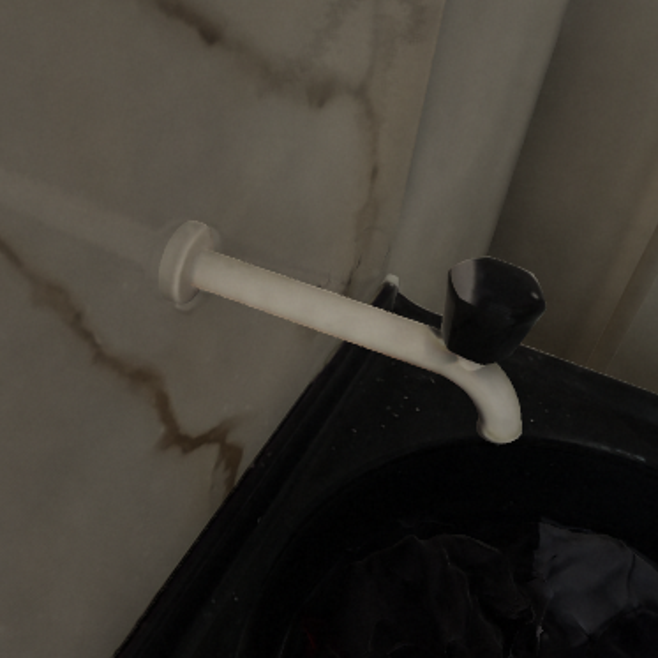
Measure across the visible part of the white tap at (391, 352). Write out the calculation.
Physical size ≈ 15.3 cm
Edge pixels: (164, 252), (520, 409)
Size in pixels = √((520 − 164)² + (409 − 252)²) = 389 px
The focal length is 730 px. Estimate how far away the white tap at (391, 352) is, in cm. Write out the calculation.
Distance from the camera = focal length × physical size / size in pixels = 730 × 15.3 / 389 = 28.7 cm
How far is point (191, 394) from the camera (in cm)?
37.1
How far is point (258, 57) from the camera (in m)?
0.301
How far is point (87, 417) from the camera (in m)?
0.286
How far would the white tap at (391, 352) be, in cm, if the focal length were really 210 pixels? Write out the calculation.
Distance from the camera = focal length × physical size / size in pixels = 210 × 15.3 / 389 = 8.3 cm
